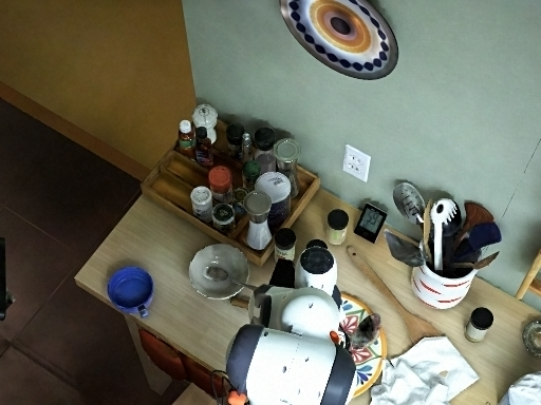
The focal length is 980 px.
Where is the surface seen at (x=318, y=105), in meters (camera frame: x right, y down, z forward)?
(0.107, -0.215, 2.185)

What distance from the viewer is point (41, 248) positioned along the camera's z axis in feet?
11.248

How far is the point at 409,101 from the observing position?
77.25 inches

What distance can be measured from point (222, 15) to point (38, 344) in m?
1.587

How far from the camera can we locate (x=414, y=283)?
2.298 metres

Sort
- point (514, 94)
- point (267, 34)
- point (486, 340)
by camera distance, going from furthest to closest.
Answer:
1. point (486, 340)
2. point (267, 34)
3. point (514, 94)

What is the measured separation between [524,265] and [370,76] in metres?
0.613

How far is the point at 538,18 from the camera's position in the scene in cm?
156.6

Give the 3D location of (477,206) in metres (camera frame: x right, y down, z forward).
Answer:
(0.444, 0.008, 2.114)

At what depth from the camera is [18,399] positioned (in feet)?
10.428

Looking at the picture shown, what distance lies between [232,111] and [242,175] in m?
0.165

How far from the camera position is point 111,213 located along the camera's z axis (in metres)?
3.490

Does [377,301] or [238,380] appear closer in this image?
[238,380]

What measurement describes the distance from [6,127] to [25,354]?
0.904 m

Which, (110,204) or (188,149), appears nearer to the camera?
(188,149)

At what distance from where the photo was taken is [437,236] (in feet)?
7.185

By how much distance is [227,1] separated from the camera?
206.5 centimetres
